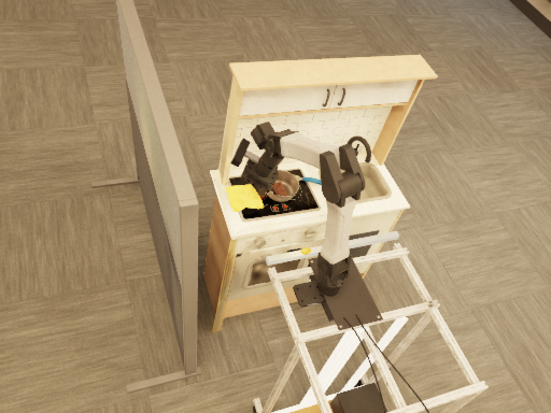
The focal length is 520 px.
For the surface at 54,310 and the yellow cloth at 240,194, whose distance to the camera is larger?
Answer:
Probably the surface at 54,310.
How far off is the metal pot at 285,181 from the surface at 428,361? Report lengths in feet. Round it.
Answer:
Estimated: 4 feet.
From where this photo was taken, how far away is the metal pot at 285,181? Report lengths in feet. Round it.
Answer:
6 feet or so.
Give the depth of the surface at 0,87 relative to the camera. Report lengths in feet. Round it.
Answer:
9 feet.
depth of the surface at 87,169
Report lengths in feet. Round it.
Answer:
8 feet or so.
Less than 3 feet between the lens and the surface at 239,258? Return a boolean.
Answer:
False
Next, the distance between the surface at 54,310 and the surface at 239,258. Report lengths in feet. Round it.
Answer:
approx 3 feet
